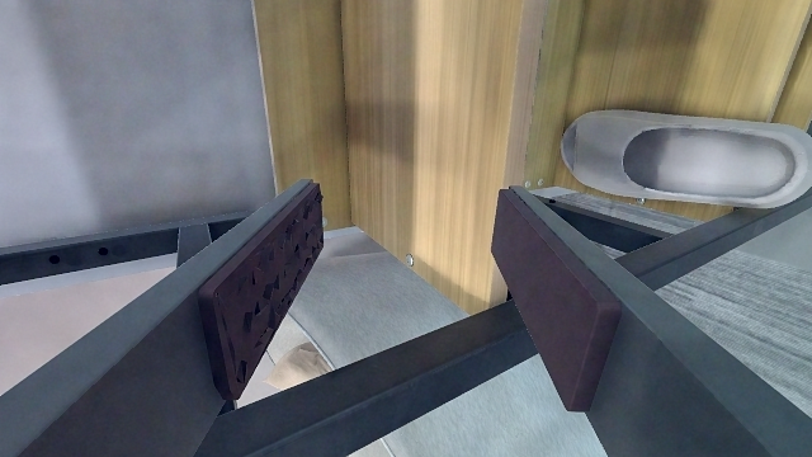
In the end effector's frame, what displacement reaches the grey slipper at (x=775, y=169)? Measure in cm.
36.9 cm to the right, 4.3 cm down and 25.5 cm forward
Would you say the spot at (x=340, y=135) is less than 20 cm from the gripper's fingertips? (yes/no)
no
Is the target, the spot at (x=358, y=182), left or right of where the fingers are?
left
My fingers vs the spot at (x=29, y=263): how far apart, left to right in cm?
31.5 cm to the left
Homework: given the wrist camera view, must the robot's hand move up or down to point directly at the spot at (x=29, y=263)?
down
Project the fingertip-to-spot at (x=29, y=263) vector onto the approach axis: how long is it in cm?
15.1 cm
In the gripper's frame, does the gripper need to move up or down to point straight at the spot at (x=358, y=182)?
down
